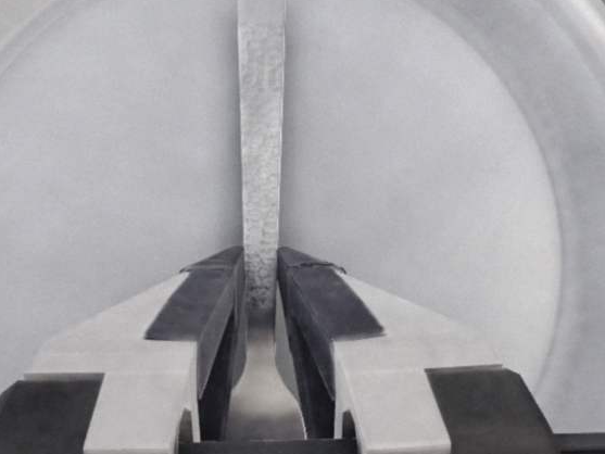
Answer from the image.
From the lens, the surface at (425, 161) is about 18.5 centimetres away.
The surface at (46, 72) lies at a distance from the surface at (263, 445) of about 15.3 centimetres.
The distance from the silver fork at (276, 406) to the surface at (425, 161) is 8.9 centimetres.
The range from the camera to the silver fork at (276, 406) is 15.8 centimetres.
